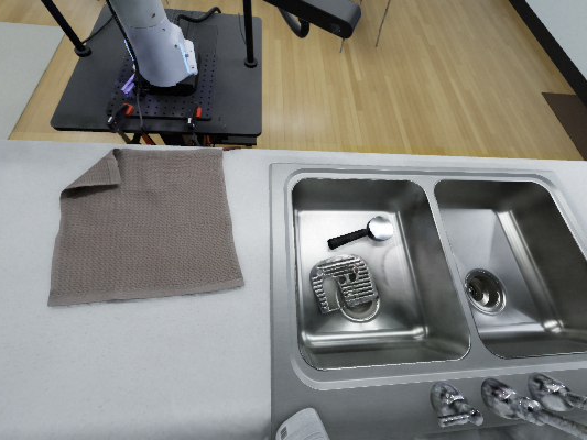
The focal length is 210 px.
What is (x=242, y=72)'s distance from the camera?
0.761 m

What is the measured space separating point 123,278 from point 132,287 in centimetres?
2.6

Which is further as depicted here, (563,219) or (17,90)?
(17,90)

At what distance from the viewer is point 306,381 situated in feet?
1.255

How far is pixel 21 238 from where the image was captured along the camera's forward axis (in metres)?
0.408

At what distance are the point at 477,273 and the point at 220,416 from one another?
29.29 inches

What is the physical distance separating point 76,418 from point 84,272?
9.14 inches

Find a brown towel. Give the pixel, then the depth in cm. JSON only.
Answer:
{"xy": [155, 223], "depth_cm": 44.8}

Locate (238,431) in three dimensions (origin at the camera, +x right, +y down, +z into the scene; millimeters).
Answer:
(-90, 346, 347)

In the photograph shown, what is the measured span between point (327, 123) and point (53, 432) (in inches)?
75.81

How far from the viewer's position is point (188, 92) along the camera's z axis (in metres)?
0.668

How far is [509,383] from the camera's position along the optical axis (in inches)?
16.58

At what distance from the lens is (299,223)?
62.2cm

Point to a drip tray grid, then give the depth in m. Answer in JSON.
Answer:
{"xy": [368, 268], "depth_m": 0.597}

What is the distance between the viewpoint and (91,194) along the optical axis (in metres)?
0.450

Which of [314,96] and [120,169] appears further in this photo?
[314,96]

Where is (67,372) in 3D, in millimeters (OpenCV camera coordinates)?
(-376, 254, 345)

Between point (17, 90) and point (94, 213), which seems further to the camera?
point (17, 90)

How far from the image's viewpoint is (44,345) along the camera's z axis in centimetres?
35.3
